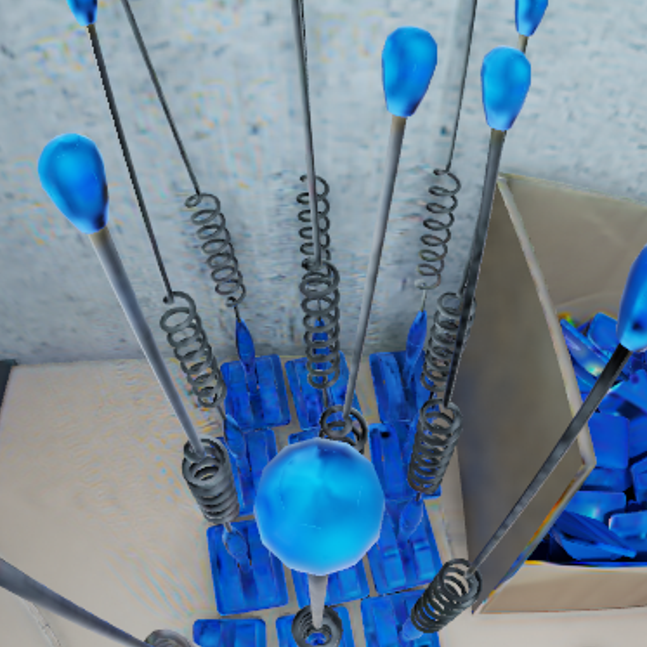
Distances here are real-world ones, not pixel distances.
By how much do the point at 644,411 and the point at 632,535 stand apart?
67 mm

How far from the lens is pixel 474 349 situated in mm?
232

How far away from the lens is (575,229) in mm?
213

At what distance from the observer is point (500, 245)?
19.4 cm

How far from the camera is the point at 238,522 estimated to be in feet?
0.78

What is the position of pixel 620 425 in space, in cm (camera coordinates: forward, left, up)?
(22.4, -14.3, -4.2)

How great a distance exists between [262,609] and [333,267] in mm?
159

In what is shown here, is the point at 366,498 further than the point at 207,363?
No

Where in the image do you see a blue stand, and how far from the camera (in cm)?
[307,484], 2.0 cm

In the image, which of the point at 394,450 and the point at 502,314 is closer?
the point at 502,314

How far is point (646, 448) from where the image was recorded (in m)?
0.23

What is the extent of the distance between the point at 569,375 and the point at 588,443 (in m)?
0.02

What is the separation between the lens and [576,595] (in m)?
0.20

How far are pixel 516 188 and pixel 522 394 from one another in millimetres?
85

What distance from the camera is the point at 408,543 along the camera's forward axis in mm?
229

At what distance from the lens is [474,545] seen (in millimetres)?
220

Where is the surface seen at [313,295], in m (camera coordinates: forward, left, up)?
(0.155, 0.003, 0.008)

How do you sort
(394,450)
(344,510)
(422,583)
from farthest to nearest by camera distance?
(394,450), (422,583), (344,510)
